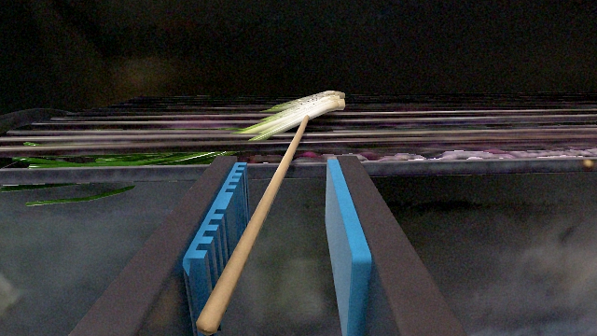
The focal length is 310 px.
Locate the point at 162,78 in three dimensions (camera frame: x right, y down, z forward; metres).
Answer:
(-0.262, -0.172, 0.601)

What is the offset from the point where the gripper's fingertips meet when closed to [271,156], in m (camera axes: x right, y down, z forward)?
(-0.022, -0.018, 0.203)

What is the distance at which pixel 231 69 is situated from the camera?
1.983 feet

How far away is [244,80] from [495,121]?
0.472 meters

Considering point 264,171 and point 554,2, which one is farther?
point 554,2

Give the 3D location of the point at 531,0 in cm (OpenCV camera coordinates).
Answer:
(44.9, -32.3, 60.0)

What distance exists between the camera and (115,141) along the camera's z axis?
0.621 feet

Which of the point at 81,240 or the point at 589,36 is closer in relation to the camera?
the point at 81,240

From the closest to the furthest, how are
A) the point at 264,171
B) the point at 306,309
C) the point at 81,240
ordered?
the point at 264,171
the point at 81,240
the point at 306,309

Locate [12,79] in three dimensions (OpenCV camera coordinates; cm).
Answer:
(-33.8, -10.4, 36.8)

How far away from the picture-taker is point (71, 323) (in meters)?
0.198

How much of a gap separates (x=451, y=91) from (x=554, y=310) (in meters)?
0.527

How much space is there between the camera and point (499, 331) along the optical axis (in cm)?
22.1

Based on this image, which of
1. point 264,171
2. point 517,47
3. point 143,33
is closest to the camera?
point 264,171

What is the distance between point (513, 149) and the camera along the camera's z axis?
0.326 m

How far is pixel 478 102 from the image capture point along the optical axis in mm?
355

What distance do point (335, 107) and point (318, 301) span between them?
12.7 centimetres

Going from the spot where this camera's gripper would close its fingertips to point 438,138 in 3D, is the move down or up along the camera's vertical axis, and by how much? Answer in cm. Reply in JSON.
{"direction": "up", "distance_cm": 2.4}

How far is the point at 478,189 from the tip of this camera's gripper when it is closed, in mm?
139

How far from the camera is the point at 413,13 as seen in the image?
59.3 centimetres

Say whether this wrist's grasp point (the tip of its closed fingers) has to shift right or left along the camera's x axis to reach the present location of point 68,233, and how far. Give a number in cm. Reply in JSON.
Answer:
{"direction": "left", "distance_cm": 12.7}

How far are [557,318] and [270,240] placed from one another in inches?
8.33

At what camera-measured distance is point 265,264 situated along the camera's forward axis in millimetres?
191

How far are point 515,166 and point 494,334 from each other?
14.2cm

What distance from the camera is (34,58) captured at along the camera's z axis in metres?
0.404

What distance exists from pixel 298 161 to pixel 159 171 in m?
0.161

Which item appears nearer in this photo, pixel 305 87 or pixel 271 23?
pixel 271 23
